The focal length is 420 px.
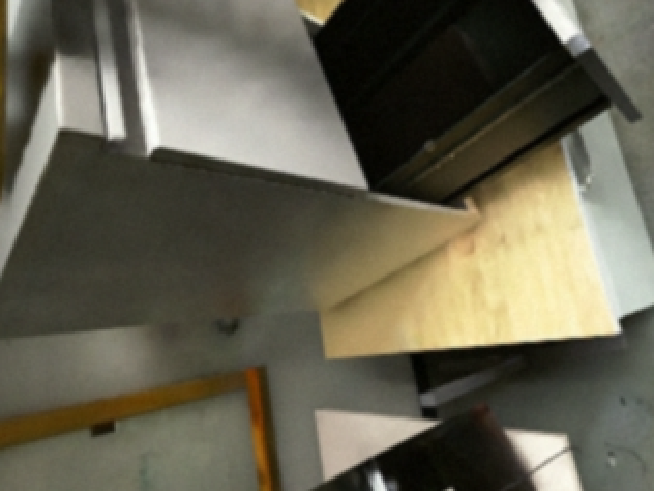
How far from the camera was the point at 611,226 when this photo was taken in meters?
0.885

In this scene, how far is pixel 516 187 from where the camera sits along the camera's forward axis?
0.730 meters

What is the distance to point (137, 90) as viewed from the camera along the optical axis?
1.215 ft

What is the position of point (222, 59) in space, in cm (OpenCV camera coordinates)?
(-11.3, -20.5, 44.8)

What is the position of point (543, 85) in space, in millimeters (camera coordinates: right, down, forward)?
(250, -186, 466)

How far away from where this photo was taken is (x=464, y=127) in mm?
509

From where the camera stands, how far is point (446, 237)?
798mm

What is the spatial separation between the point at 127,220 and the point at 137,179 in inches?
2.89

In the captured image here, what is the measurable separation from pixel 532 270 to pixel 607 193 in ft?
1.364

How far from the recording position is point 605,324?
629mm

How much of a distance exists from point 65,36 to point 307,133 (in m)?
0.246

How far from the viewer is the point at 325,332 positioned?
3.500ft

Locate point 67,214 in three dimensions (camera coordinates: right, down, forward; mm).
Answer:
(-236, -30, 386)

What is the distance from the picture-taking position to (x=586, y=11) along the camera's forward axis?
56.24 inches

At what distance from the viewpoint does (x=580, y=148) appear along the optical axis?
0.726 metres
